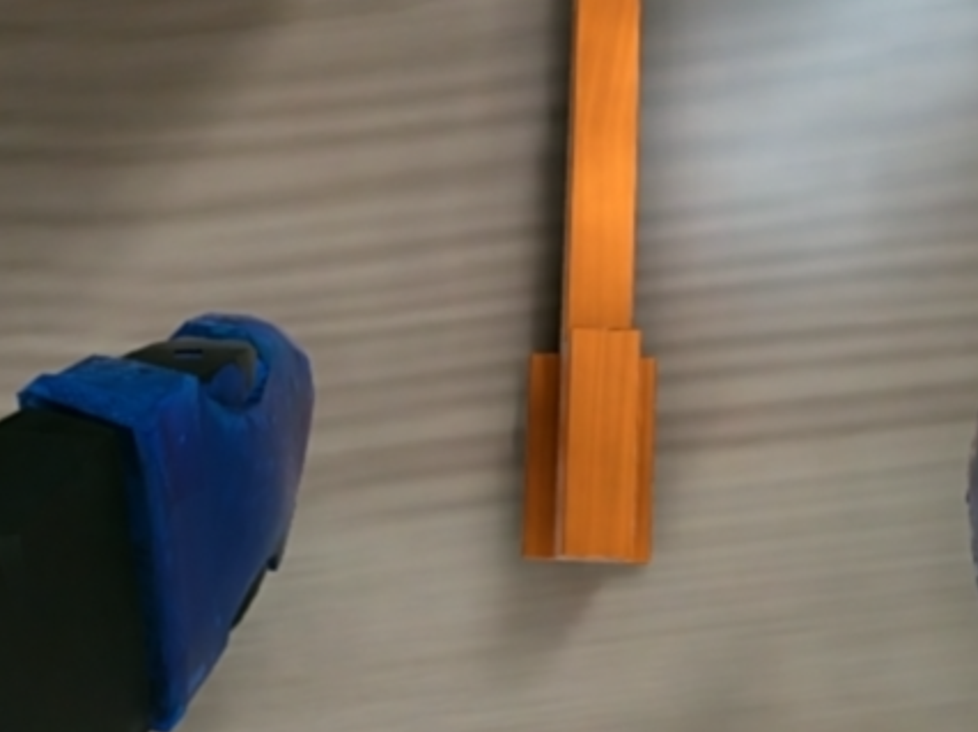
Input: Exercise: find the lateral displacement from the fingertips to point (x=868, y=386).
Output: Right 1.4 inches
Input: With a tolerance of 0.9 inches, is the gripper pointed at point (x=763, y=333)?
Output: No
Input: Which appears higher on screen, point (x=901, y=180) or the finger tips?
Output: Point (x=901, y=180)
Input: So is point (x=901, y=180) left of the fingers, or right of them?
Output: Right
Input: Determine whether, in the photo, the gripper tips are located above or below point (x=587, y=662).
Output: Above
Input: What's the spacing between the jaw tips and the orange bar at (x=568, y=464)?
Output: Approximately 1.3 inches
